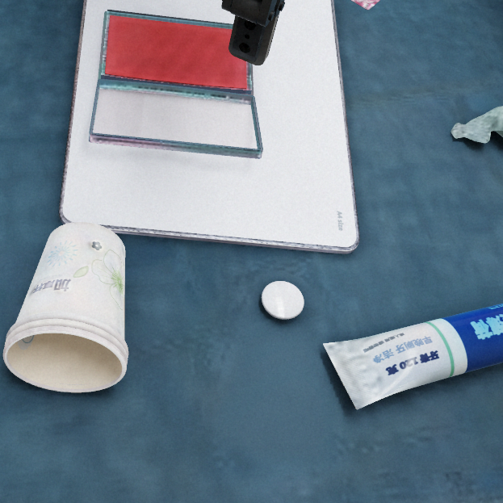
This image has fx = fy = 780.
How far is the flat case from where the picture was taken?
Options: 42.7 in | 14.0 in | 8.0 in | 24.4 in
24.4 in
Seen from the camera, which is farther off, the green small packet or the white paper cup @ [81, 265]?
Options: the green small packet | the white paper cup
the green small packet
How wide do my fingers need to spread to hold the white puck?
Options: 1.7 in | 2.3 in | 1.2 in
1.2 in
